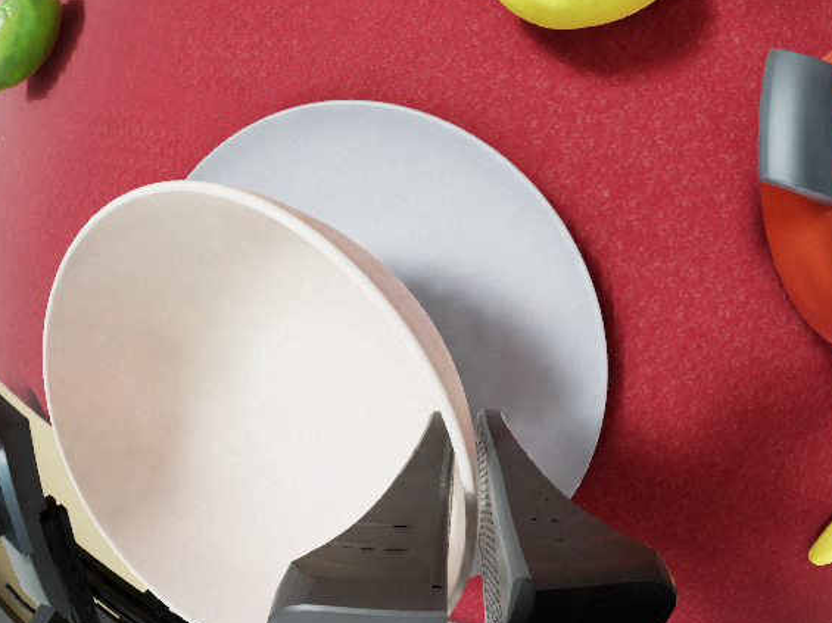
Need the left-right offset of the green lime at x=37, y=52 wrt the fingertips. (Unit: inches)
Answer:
left: 11.0 in
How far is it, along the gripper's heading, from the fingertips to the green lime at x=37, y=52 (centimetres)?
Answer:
14.5 cm
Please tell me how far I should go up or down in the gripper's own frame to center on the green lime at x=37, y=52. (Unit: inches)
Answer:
up: 7.2 in
